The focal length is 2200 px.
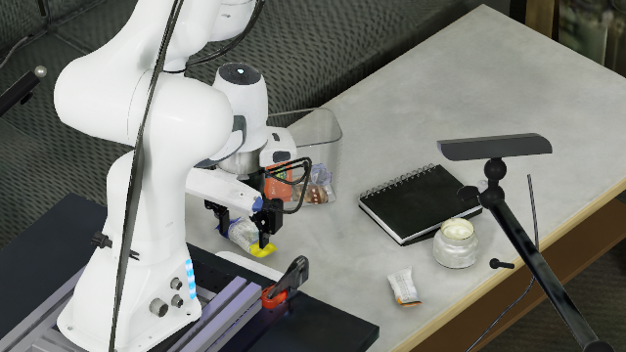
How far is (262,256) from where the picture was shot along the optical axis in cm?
383.8

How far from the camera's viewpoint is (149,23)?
3019 millimetres

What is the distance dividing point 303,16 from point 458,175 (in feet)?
2.17

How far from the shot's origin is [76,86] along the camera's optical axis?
3.01 m

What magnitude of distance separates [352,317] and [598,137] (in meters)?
0.99

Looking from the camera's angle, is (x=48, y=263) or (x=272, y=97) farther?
(x=272, y=97)

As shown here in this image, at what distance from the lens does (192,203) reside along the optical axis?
396.2 centimetres

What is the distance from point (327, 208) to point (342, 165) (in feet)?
0.42

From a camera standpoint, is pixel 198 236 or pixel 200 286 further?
pixel 198 236

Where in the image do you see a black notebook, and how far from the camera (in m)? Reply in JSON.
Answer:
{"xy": [406, 205], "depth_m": 3.927}

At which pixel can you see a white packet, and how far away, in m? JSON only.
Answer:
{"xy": [409, 295], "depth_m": 3.756}

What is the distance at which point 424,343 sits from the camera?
13.319 ft

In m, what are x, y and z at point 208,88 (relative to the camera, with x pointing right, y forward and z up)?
(-0.142, 2.995, 0.119)

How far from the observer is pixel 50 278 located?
11.045ft

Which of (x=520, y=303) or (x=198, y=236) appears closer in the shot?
(x=198, y=236)

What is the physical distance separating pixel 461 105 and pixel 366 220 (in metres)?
0.39

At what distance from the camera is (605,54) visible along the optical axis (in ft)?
15.66

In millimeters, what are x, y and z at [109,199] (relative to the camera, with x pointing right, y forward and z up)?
(-289, 3109, -34)

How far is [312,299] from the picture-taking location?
10.936 feet

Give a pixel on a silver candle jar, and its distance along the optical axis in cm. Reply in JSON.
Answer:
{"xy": [458, 235], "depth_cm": 383.0}
